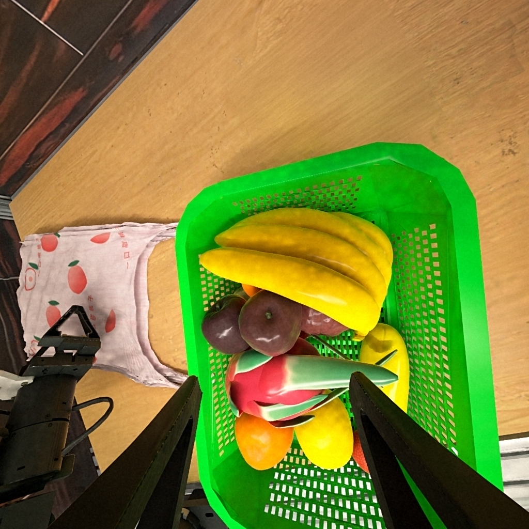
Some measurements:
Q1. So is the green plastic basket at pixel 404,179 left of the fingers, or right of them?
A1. right

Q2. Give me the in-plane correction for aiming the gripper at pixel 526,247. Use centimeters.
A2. 27.2 centimetres to the right; 1.3 centimetres up

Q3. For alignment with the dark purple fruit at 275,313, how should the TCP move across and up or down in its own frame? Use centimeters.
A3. 0.8 centimetres to the right; 2.7 centimetres down

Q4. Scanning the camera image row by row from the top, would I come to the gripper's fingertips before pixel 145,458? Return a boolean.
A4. true

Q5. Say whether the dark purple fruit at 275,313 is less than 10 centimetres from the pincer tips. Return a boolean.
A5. true

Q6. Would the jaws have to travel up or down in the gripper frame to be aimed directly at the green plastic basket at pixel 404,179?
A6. up

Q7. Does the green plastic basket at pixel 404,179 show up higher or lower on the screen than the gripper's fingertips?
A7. higher

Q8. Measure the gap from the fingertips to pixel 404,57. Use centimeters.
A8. around 36.6 centimetres

